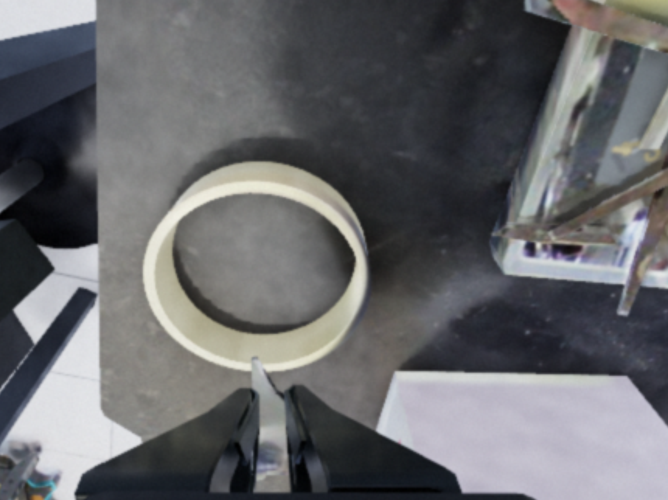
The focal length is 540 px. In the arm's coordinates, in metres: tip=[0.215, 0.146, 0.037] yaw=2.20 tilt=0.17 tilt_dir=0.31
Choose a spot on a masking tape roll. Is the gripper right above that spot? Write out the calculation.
Masking tape roll: at (224, 347)
Where the gripper would land: (289, 257)
Offset right in the image ≈ -0.030 m
Offset up in the image ≈ -0.041 m
Image right, in the arm's axes = (cos(yaw), sin(yaw)) = (cos(2.20), sin(2.20)) = (-0.589, 0.808)
Image up, in the arm's axes = (-sin(yaw), cos(yaw)) = (-0.808, -0.589)
Move = offset right × image right + offset up × image up = -0.030 × (-0.589, 0.808) + (-0.041) × (-0.808, -0.589) = (0.051, 0.000) m
New position = tip + move = (0.215, 0.146) + (0.051, 0.000) = (0.266, 0.146) m
Distance to move = √(0.051² + 0.000²) = 0.051 m
Lined up (within 0.02 m)? 0.051 ≥ 0.02, so no
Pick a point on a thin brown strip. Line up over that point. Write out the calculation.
Thin brown strip: at (615, 19)
Where the gripper would land: (289, 257)
Offset right in the image ≈ 0.102 m
Offset up in the image ≈ 0.099 m
Image right, in the arm's axes = (cos(yaw), sin(yaw)) = (cos(2.20), sin(2.20)) = (-0.589, 0.808)
Image up, in the arm's axes = (-sin(yaw), cos(yaw)) = (-0.808, -0.589)
Move = offset right × image right + offset up × image up = 0.102 × (-0.589, 0.808) + 0.099 × (-0.808, -0.589) = (-0.140, 0.024) m
New position = tip + move = (0.215, 0.146) + (-0.140, 0.024) = (0.075, 0.170) m
Distance to move = √((-0.140)² + 0.024²) = 0.142 m
Lined up to begin with (within 0.02 m)? 0.142 ≥ 0.02, so no
